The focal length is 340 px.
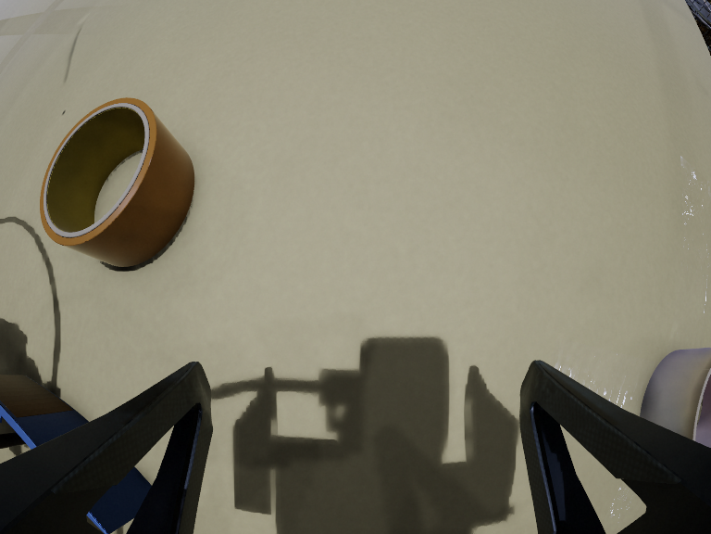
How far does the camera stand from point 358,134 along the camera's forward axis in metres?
0.191

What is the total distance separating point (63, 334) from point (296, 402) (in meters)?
0.169

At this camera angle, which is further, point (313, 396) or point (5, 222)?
point (5, 222)

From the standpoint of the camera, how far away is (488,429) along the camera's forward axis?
0.501 ft

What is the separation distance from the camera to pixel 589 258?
0.563 ft

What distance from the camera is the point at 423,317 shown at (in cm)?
16.7

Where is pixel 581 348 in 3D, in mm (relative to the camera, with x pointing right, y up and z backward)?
(128, -46, -160)

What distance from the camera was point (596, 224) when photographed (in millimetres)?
176

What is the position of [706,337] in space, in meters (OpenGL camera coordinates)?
(0.265, -0.053, -0.155)

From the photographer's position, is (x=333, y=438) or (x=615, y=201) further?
(x=615, y=201)

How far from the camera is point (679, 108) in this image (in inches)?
7.96

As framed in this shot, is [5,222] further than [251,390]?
Yes

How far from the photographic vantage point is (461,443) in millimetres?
152

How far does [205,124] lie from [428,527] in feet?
0.901

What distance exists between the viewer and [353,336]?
166 millimetres

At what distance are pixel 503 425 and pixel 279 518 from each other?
12.8cm

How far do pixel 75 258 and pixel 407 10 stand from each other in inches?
12.23

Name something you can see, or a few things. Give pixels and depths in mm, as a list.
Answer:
- brown tape roll [152, 195]: 147 mm
